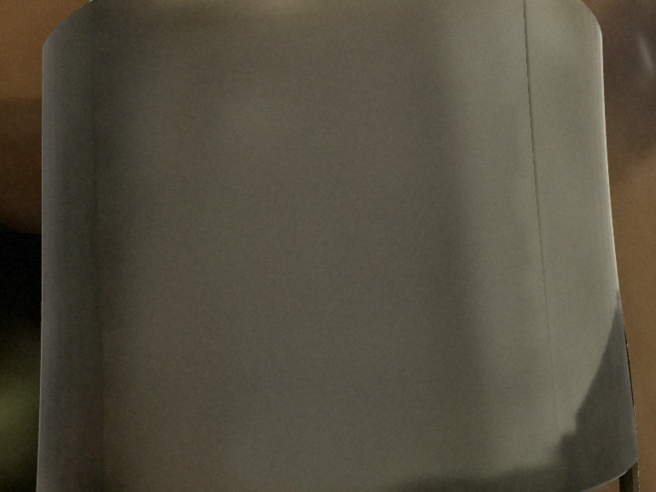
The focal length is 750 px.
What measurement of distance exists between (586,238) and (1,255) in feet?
0.26

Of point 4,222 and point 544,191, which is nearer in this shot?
point 544,191

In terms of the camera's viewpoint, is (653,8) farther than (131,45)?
Yes

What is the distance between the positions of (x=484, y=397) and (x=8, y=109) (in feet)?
0.32

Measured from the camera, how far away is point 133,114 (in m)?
0.06

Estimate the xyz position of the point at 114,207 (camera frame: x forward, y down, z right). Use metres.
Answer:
(0.061, -0.003, -0.018)

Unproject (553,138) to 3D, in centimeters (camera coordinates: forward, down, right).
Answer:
(6.3, -0.9, 1.9)

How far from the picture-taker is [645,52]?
0.398 feet

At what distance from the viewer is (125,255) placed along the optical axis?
6.0 cm

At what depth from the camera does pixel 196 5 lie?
63 mm

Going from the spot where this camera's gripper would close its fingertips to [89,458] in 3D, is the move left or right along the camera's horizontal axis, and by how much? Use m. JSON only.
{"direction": "left", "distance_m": 0.020}

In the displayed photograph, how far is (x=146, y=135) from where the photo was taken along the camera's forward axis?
2.42 inches

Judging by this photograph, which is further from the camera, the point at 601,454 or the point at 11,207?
the point at 11,207

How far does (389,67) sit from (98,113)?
0.02 meters

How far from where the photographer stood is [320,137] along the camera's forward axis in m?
0.06

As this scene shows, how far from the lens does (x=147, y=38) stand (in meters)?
0.06

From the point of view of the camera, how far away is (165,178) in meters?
0.06

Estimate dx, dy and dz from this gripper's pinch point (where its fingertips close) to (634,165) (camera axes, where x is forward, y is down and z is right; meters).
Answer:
(0.047, -0.022, 0.047)

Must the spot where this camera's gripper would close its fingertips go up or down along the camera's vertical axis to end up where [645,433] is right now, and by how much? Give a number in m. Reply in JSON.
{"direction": "down", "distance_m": 0.019}

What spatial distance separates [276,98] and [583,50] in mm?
29

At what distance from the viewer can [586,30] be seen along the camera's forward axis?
0.230 feet

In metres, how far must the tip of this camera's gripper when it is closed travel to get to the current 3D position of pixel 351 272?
0.01

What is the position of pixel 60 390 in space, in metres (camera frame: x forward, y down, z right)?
(0.064, 0.012, -0.023)

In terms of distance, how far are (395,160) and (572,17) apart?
2.2cm
